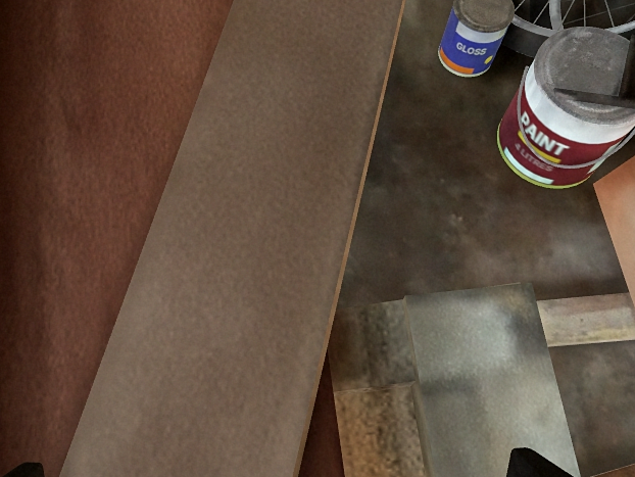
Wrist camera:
| nearer to lens (the point at <31, 307> / the small blue paint can at <458, 57>) | The point at <31, 307> |
| the point at <201, 315> depth value | 160 mm |
| the point at <290, 257> z distance from camera | 168 mm |
| depth to the point at <117, 54> | 211 mm |
| nearest to cam (the point at <527, 116>|the point at <245, 56>) | The point at <245, 56> |
